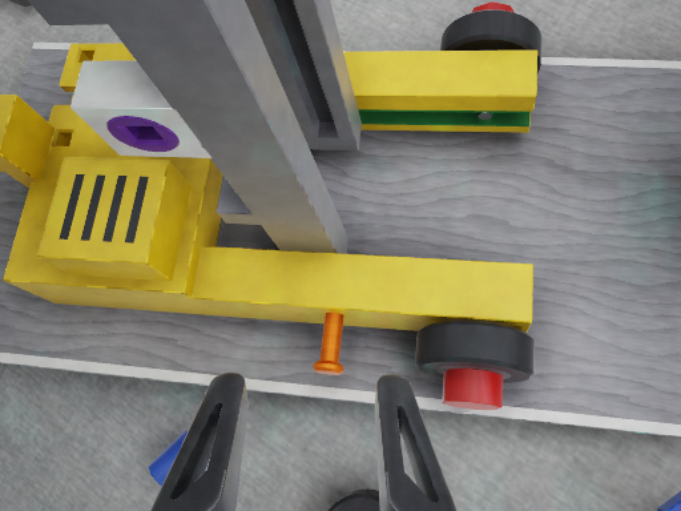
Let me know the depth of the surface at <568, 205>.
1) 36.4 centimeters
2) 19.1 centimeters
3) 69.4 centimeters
2
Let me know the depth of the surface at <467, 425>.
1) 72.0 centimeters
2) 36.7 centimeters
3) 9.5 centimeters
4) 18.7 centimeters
4
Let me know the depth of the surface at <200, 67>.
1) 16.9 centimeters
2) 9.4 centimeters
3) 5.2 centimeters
2
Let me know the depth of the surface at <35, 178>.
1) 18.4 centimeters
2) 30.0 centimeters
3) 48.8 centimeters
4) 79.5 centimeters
1
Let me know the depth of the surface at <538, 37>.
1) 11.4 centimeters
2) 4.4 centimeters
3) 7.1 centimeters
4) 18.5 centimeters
4
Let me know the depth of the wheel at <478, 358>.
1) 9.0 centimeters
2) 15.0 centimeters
2
